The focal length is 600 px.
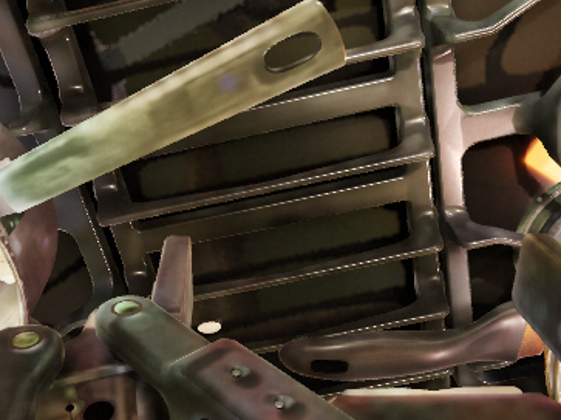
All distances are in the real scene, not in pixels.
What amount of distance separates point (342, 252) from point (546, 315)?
0.28 metres

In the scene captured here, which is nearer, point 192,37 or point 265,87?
point 265,87

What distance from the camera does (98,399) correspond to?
0.345ft

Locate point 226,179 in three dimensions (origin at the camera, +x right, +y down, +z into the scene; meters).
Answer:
(-0.037, -0.020, 0.401)

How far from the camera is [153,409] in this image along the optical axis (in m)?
0.11

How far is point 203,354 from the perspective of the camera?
0.09m

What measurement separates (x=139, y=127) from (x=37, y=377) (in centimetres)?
14.7

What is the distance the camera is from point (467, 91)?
0.39 m

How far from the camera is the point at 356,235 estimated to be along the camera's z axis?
42.7 centimetres

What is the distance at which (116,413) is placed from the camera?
10.8cm

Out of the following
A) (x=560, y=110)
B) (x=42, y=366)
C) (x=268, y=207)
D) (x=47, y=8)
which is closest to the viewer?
(x=42, y=366)

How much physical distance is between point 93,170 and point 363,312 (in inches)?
10.84

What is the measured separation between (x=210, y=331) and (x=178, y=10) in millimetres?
235

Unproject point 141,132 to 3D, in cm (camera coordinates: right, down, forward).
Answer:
(-5.4, -3.0, 23.0)

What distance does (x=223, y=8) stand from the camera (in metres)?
0.35

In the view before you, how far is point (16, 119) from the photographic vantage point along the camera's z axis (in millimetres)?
330

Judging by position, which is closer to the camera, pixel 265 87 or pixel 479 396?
pixel 479 396

